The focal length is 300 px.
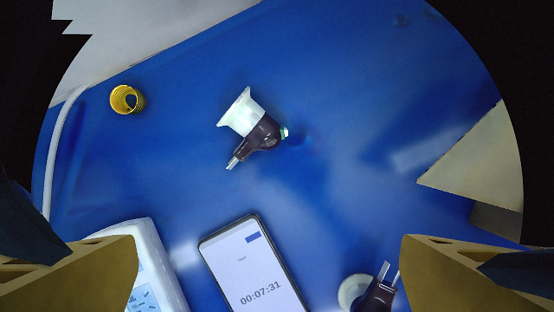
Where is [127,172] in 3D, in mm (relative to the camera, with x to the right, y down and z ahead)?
(-162, 17, 323)

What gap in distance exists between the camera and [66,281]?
0.211 ft

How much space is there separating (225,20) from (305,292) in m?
0.297

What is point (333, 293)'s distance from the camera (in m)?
0.315

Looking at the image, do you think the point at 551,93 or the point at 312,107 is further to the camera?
the point at 312,107

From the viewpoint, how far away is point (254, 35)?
0.308 meters

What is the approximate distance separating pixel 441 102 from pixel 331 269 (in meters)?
0.204

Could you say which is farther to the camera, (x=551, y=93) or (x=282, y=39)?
(x=282, y=39)

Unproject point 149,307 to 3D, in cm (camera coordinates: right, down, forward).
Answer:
(-12.6, 14.9, 29.4)

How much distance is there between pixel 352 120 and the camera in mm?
305

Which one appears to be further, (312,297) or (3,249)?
(312,297)

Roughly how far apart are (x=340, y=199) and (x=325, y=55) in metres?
0.149

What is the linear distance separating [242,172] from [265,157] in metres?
0.029

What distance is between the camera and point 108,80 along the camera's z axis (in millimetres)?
320

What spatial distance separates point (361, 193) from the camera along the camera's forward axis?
0.308 metres

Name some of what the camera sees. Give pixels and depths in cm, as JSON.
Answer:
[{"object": "plug-in electrical fixture", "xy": [253, 130], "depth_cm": 27.6}, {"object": "phone", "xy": [241, 264], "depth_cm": 31.0}, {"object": "gold threaded socket shell", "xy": [117, 105], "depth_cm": 31.0}]

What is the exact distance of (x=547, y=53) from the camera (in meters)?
0.014

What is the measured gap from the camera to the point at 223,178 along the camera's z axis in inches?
12.47
